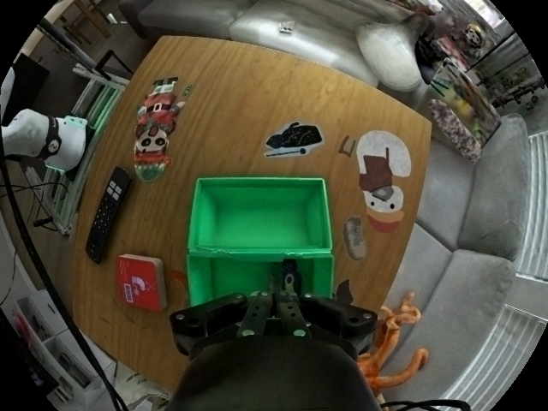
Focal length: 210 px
(1) How far off is the point at <482, 297> from whoever took this picture? Round it.
Solution: 48 centimeters from the camera.
(2) Checking: how far is the white pillow located at <401, 68> from my camera right now? Round it.
Solution: The white pillow located at <401, 68> sits about 63 centimeters away.
(3) Camera distance of the point at <335, 340>? Round it.
Solution: Looks like 9 centimeters.
(4) What's the range from the camera to the black remote control located at <116, 190>? Round it.
Solution: 23 centimeters from the camera.
